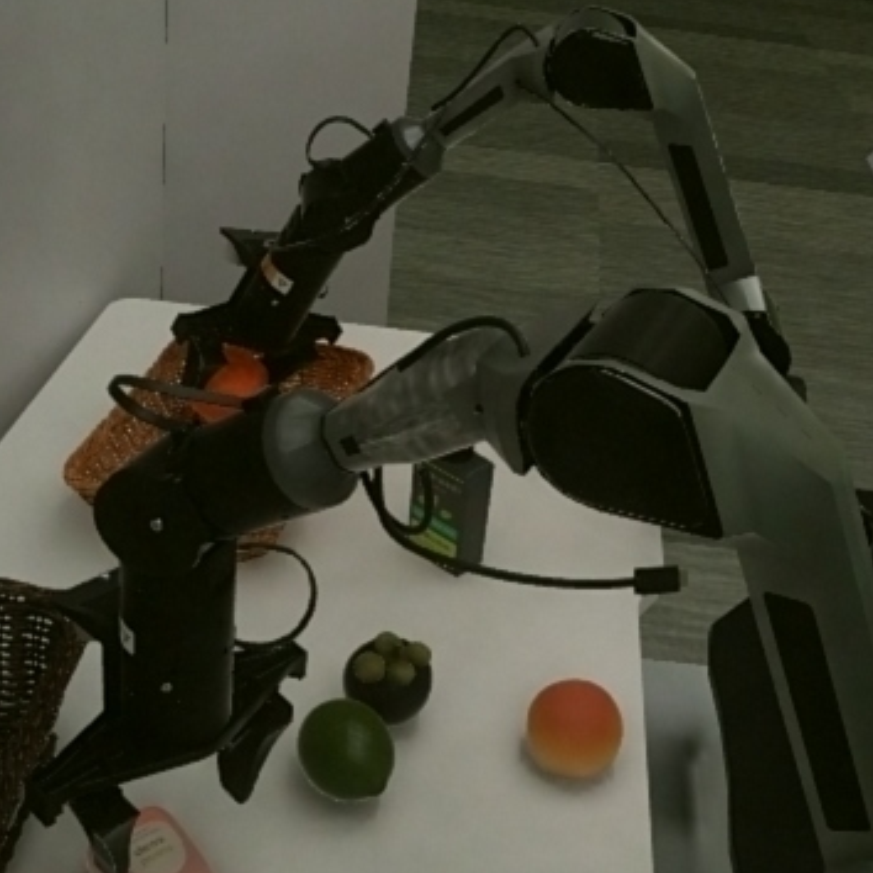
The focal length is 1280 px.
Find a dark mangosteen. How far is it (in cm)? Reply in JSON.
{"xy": [390, 679], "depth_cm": 88.0}
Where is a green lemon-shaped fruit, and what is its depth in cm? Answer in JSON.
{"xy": [346, 738], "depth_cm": 82.7}
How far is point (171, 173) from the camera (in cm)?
156.9
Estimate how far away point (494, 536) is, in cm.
113.6
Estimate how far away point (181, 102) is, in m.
1.540
